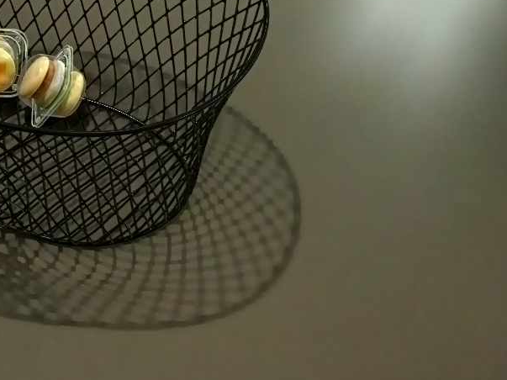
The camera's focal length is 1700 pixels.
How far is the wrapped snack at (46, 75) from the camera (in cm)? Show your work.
True size ≈ 3.4 cm
Endpoints: (38, 53), (63, 117)
Size in pixels = √((63 - 38)² + (117 - 53)²) = 69 px
Distance from the camera = focal length · true size / size in pixels = 1700 · 3.4 / 69 = 83.8 cm
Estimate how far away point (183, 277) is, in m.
0.799
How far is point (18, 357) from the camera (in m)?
0.749
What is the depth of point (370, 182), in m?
0.867
